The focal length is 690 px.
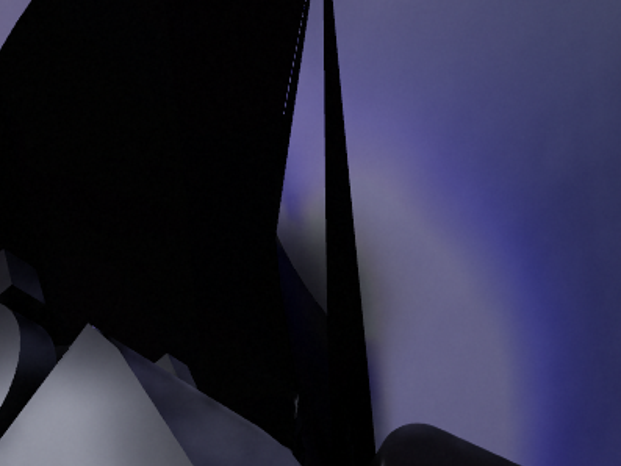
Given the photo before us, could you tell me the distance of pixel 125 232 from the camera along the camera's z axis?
0.429ft

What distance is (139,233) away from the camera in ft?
0.423

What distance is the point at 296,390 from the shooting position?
0.116 metres

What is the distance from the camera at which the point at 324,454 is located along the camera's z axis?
9.48 inches

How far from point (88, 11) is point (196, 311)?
0.183 ft

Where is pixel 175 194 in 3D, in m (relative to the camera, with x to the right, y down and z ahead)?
(-0.024, -0.007, 0.121)

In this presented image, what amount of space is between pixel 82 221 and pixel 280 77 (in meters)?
0.054

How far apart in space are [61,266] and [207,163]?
0.049m

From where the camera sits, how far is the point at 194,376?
138 millimetres

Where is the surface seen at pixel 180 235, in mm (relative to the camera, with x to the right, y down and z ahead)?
(-23, 0, 124)

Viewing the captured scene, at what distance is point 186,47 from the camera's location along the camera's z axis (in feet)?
0.353

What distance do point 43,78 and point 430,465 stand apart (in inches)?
3.62

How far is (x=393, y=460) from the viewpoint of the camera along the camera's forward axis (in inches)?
3.99

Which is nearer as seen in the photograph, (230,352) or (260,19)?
(260,19)

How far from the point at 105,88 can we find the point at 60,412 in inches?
3.37

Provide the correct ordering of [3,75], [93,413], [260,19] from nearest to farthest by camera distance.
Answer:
1. [93,413]
2. [260,19]
3. [3,75]

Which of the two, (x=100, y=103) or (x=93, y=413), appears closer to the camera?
(x=93, y=413)

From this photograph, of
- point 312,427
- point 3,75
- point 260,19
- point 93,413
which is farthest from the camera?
point 312,427

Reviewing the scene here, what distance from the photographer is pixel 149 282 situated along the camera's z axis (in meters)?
0.133

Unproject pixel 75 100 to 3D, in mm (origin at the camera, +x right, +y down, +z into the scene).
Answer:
(-42, -23, 121)

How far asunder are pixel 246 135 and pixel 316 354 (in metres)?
0.116

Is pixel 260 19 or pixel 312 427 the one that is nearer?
pixel 260 19

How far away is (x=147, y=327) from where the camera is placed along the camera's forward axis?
0.140 meters
